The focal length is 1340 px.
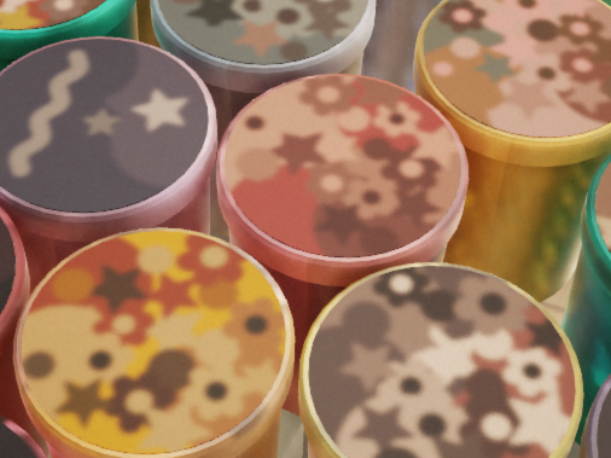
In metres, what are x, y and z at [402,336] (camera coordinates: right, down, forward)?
(0.017, 0.019, 0.238)

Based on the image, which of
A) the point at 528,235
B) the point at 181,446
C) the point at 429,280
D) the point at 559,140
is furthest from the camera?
the point at 528,235

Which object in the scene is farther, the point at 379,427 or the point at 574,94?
the point at 574,94

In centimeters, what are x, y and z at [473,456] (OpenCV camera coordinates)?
(2.8, 3.8, 22.4)

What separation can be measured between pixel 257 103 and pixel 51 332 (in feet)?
0.217

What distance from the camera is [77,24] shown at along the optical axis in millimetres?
285

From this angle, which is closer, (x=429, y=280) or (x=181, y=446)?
(x=181, y=446)

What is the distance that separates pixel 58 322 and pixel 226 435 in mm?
38

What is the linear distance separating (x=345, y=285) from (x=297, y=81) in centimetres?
4.8

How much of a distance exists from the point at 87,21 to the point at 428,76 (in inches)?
2.91

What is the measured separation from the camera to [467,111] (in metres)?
0.271

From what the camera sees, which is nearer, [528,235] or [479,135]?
[479,135]

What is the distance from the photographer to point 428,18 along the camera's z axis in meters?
0.288

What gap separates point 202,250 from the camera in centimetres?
24.8

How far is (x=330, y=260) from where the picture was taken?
0.248m

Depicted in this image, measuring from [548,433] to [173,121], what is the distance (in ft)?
0.318

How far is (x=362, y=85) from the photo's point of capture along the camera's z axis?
27.5cm

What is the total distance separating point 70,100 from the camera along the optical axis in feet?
0.887

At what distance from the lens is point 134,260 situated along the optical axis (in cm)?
24.6

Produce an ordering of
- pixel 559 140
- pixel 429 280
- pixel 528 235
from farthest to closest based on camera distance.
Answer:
pixel 528 235 > pixel 559 140 > pixel 429 280

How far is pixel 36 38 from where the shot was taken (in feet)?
0.928

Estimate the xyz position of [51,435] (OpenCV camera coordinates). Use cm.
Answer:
(-4.3, 3.5, 22.7)

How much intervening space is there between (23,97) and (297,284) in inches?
2.69
